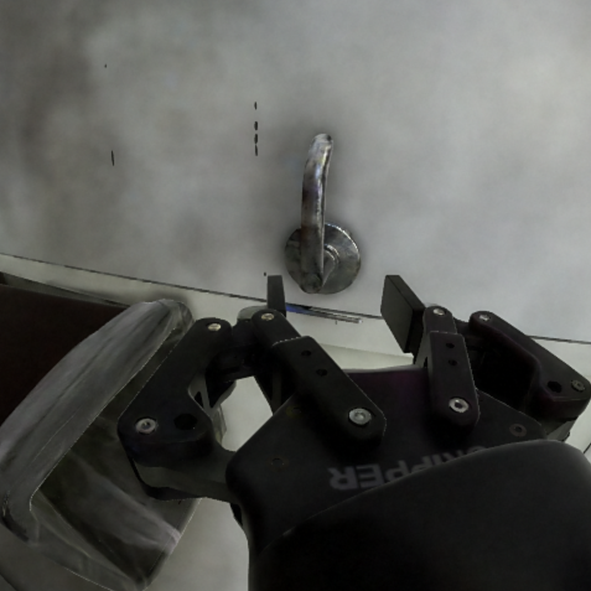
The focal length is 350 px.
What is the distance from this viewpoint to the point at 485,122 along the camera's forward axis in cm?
27.5

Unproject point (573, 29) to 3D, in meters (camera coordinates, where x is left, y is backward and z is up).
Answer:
(-0.279, -0.193, 0.252)

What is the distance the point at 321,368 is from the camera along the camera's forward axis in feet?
0.292

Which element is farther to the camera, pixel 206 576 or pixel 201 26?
pixel 206 576

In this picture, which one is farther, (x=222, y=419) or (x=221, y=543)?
(x=221, y=543)

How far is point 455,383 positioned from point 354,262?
298 mm

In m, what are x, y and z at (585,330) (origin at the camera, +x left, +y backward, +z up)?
(-0.369, -0.339, -0.050)

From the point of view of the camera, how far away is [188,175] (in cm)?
39.0

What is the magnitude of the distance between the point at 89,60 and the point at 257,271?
0.379 metres

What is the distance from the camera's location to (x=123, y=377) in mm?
357

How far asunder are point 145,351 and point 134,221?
0.609 ft

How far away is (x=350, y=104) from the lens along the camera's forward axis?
1.002 feet

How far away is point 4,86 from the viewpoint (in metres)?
0.390

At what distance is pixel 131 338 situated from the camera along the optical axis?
1.285 ft

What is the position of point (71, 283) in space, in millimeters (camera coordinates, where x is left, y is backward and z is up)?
(415, -558, 18)

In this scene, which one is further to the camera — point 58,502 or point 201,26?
point 58,502

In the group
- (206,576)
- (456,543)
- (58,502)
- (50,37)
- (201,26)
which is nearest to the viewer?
(456,543)

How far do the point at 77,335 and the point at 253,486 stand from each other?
46.2cm

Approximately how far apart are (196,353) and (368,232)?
11.80 inches

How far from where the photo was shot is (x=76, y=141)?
409mm

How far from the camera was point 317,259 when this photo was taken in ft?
1.060

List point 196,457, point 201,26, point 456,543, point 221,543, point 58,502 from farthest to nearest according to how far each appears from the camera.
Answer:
point 221,543, point 58,502, point 201,26, point 196,457, point 456,543

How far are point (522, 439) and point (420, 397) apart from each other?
3.1cm
